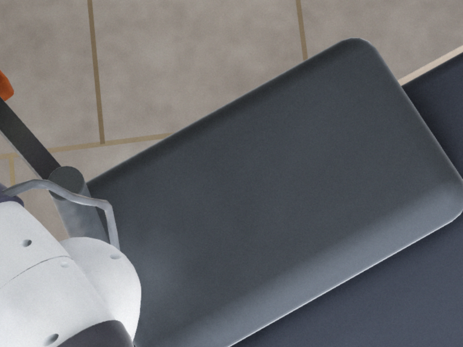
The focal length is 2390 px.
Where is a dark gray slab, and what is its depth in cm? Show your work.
Location: (320, 126)
Edge pixels: (213, 111), (318, 296)
Size in the image = √((318 - 213)² + (296 - 111)²) = 213 px
Actual size ≈ 22.1 cm
Distance = focal length × actual size / size in the image = 2390 × 22.1 / 213 = 248.0 cm
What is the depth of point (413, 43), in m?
3.481
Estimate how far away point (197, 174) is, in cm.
241.8
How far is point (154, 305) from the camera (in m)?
2.373
